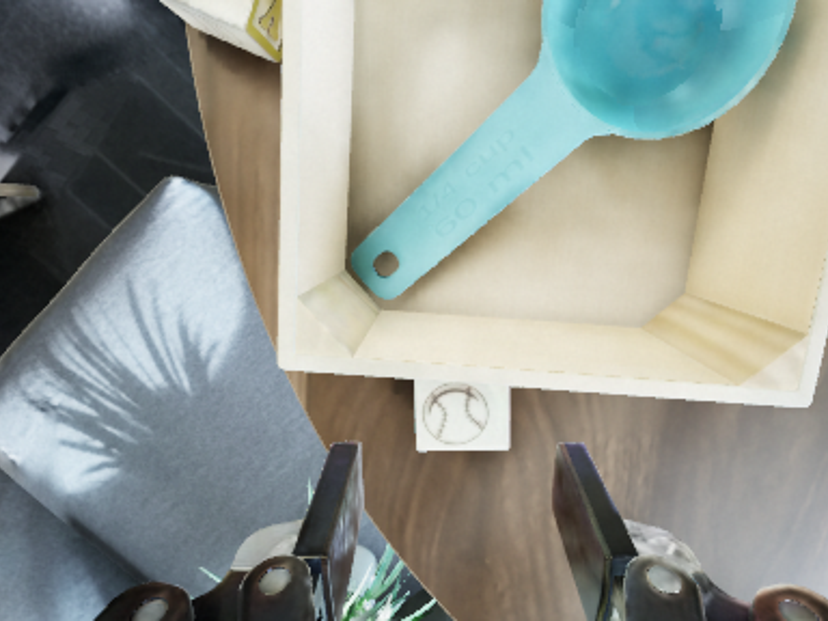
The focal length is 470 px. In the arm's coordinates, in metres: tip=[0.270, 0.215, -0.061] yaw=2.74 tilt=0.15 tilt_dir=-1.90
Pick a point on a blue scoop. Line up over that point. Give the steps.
Blue scoop: pixel (613, 57)
Going straight down, the gripper lands at: (453, 429)
Offset right in the image ≈ 0.051 m
Offset up in the image ≈ 0.117 m
Image right, in the arm's axes = (cos(yaw), sin(yaw)) = (cos(2.74), sin(2.74)) = (-0.920, 0.391)
Image up, in the arm's axes = (-sin(yaw), cos(yaw)) = (-0.391, -0.920)
Move = offset right × image right + offset up × image up = 0.051 × (-0.920, 0.391) + 0.117 × (-0.391, -0.920) = (-0.093, -0.088) m
New position = tip + move = (0.270, 0.215) + (-0.093, -0.088) = (0.177, 0.127) m
Distance to move = √((-0.093)² + (-0.088)²) = 0.128 m
Lined up before moving (within 0.02 m)? 0.128 ≥ 0.02, so no
